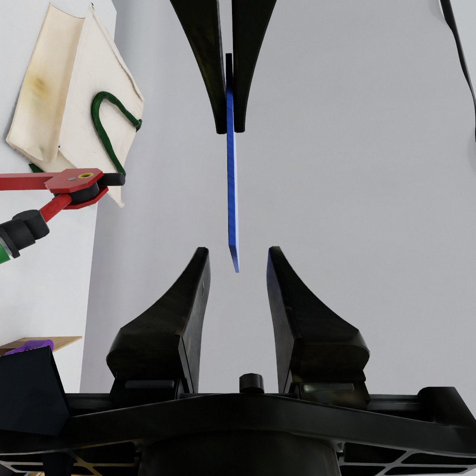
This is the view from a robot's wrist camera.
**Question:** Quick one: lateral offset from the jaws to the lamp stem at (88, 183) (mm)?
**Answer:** 156 mm to the left

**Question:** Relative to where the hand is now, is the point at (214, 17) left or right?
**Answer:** left

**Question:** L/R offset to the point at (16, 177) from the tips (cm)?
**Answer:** 25.7 cm to the left

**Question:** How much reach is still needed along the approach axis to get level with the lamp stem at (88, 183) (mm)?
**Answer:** about 142 mm

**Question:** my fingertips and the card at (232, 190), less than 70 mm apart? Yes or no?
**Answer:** yes

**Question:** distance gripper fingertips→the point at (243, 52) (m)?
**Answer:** about 0.108 m

